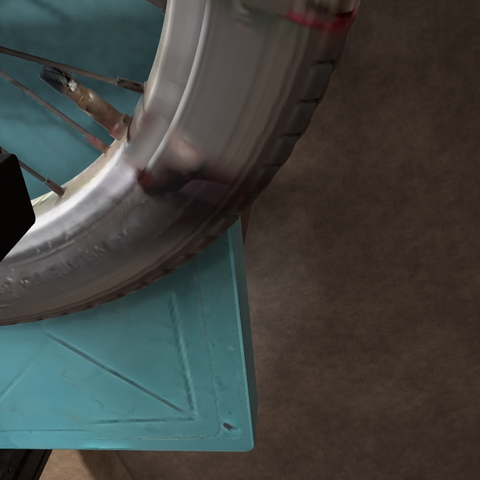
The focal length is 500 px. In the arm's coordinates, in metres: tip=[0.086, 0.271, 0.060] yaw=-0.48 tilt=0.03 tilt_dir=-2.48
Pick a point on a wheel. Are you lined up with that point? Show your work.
Wheel: pixel (159, 204)
Spot straight below the gripper: (286, 61)
Offset right in the image ≈ -0.049 m
Offset up in the image ≈ -0.056 m
Image right, in the arm's axes = (cos(yaw), sin(yaw)) = (cos(-0.48), sin(-0.48)) = (0.887, -0.462)
Image up, in the arm's axes = (-sin(yaw), cos(yaw)) = (0.462, 0.887)
Move = offset right × image right + offset up × image up = -0.049 × (0.887, -0.462) + (-0.056) × (0.462, 0.887) = (-0.069, -0.027) m
Goal = tip + move = (0.086, 0.271) + (-0.069, -0.027) = (0.017, 0.244) m
Length of the move = √((-0.069)² + (-0.027)²) = 0.074 m
Lined up (within 0.02 m)? 0.074 ≥ 0.02, so no
